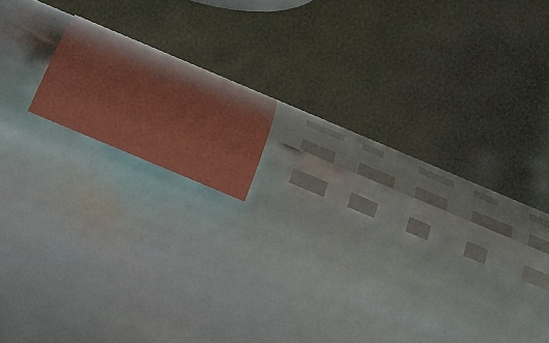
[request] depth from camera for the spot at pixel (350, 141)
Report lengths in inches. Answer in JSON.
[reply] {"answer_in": 27.8}
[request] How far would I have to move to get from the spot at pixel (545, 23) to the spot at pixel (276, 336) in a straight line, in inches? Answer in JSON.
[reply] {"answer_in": 12.1}
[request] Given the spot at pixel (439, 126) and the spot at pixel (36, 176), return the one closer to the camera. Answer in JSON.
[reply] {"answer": "spot at pixel (36, 176)"}
